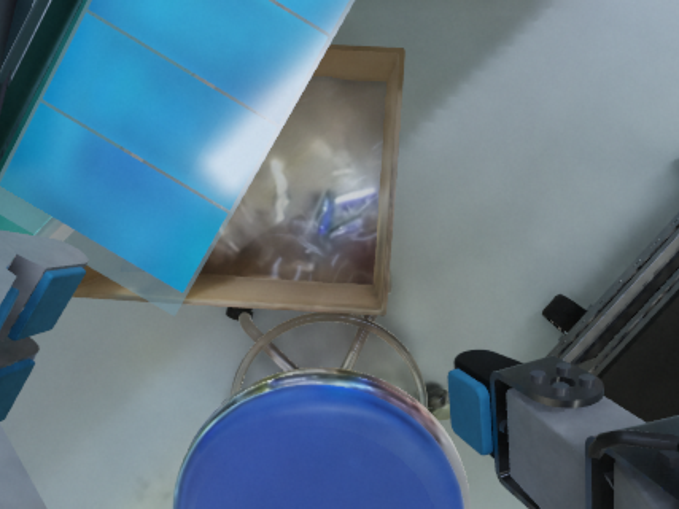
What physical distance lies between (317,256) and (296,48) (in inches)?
22.73

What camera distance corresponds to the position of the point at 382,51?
2.016ft

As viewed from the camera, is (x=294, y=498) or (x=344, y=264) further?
(x=344, y=264)

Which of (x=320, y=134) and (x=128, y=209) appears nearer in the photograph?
(x=128, y=209)

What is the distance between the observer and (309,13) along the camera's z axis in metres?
0.239

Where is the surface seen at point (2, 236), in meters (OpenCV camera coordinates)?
(-0.092, -0.005, 0.151)

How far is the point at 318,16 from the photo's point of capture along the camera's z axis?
0.240m

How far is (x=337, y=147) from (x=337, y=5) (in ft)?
1.835

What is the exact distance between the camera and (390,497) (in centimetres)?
57.8

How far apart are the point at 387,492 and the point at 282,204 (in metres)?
0.412

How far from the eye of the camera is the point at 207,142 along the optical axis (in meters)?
0.247

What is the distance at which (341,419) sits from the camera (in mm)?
563

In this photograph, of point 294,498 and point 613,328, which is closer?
point 294,498

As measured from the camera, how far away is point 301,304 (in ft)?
2.166

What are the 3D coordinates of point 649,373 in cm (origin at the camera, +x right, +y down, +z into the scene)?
(34.9, 13.3, 64.1)

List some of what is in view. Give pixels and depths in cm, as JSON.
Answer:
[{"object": "clear backing sheet", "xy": [7, 209], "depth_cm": 25.2}, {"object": "blue film", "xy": [180, 220], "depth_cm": 25.1}]

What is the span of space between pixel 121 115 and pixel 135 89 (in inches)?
0.51

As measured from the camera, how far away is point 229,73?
243 millimetres
